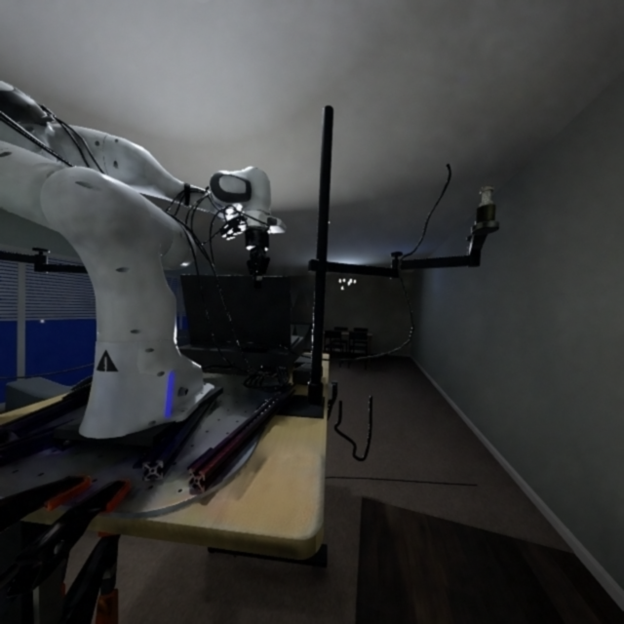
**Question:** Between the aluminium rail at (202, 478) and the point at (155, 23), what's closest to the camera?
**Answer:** aluminium rail at (202, 478)

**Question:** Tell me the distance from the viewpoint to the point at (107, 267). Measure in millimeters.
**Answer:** 300

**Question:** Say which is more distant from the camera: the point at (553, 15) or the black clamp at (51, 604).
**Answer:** point at (553, 15)

